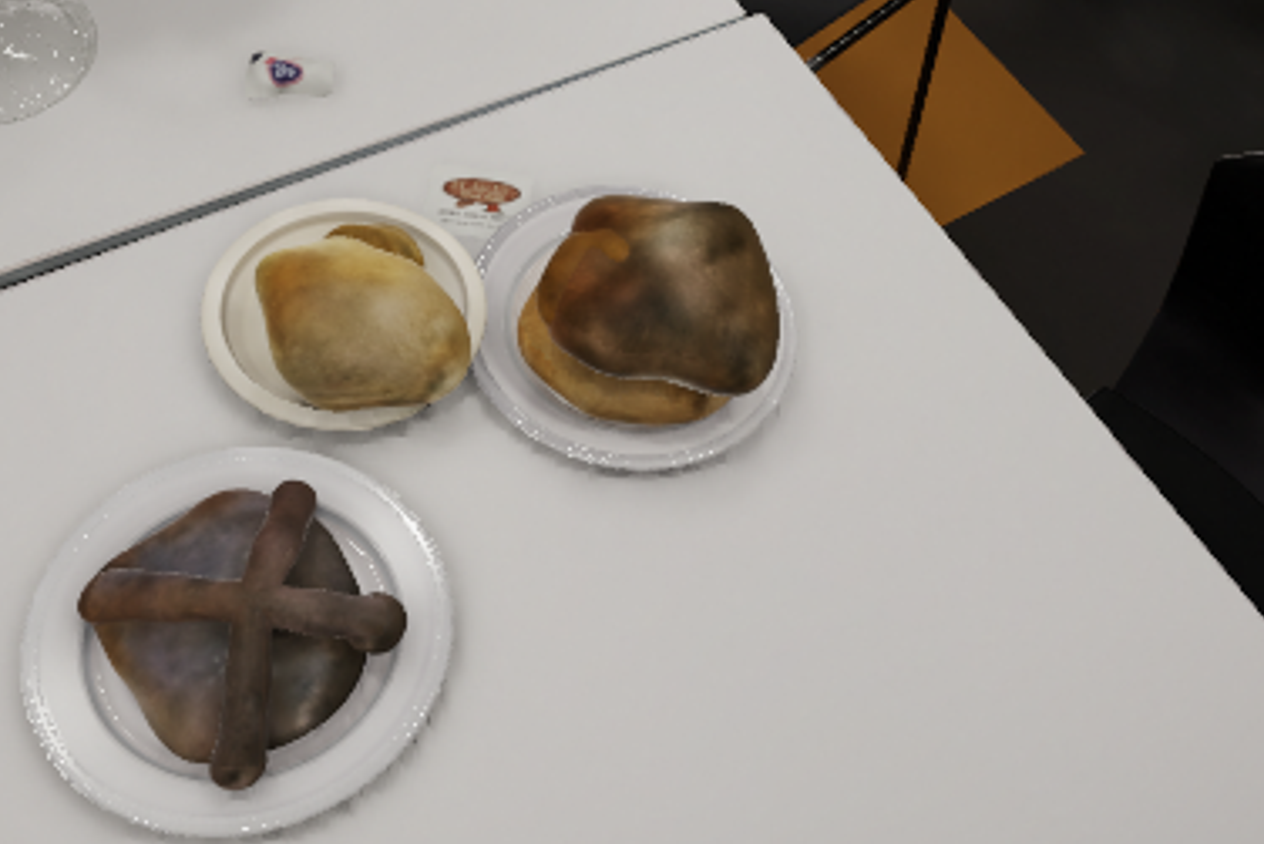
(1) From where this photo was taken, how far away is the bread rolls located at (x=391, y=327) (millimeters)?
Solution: 720
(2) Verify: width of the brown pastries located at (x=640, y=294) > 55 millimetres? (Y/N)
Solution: Y
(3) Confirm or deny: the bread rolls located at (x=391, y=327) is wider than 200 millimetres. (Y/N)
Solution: N
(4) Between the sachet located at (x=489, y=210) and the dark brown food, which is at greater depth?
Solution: sachet
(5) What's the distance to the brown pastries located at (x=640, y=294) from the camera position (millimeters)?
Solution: 734
